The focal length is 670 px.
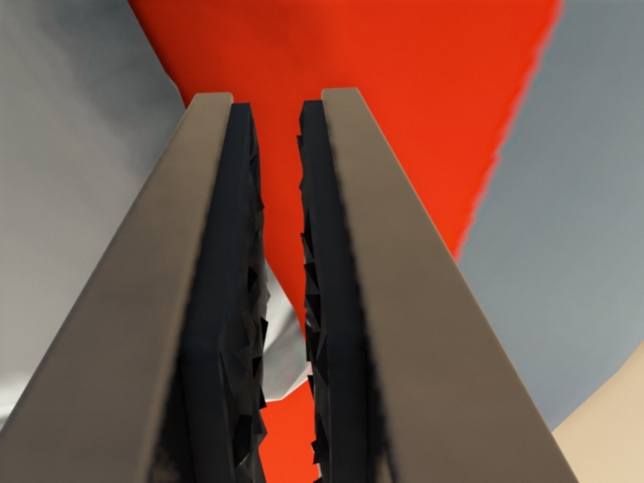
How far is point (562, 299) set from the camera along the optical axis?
135 mm

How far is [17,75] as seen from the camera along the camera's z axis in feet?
0.290

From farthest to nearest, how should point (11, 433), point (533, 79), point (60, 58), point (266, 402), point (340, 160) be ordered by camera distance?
point (266, 402)
point (533, 79)
point (60, 58)
point (340, 160)
point (11, 433)

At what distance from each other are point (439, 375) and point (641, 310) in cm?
11.9

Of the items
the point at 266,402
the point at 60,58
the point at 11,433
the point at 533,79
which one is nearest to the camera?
the point at 11,433

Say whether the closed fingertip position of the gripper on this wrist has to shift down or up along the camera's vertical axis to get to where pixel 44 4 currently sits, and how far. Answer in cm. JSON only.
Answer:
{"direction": "up", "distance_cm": 2.4}

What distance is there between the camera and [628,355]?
14.6 cm

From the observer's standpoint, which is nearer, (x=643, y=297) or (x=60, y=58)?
(x=60, y=58)

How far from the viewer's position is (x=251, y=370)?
0.050 m

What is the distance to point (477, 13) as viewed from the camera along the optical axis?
0.101 metres

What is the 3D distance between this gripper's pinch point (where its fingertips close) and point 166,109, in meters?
0.029

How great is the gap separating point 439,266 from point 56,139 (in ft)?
0.235

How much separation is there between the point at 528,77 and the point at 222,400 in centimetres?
8.7

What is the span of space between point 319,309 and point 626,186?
0.093 metres

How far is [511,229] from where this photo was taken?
12.6 centimetres

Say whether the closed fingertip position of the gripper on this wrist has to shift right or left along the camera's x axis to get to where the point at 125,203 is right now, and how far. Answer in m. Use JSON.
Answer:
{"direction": "left", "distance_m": 0.025}

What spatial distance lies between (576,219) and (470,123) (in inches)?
1.12

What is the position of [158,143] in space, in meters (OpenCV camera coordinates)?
(-0.024, -0.014, 0.098)

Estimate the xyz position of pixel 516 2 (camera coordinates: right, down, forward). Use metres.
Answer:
(0.029, -0.035, 0.100)

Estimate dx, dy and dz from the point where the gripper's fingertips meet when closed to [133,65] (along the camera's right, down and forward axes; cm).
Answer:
(-2.1, -1.9, 1.4)

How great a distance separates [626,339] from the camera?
5.55 inches

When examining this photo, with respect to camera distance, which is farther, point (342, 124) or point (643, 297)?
point (643, 297)

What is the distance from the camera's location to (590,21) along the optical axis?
10.0 centimetres

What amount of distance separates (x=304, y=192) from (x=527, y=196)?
0.236ft

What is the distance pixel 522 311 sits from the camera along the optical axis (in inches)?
5.46

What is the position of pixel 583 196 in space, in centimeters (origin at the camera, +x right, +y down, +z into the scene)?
(4.6, -0.8, 12.0)
